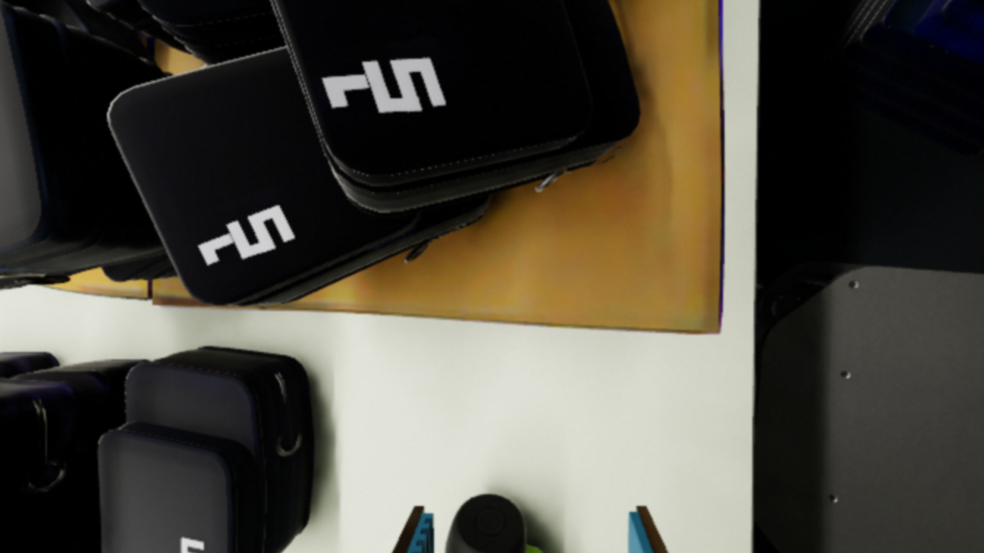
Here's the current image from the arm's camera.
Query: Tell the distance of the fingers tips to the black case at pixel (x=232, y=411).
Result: 27.7 cm
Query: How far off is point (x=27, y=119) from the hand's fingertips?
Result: 32.2 cm
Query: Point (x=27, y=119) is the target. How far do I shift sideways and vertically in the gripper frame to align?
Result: left by 26.8 cm / up by 16.3 cm
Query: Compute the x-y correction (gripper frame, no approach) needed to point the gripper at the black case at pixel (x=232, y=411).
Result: left by 23.3 cm / down by 3.7 cm
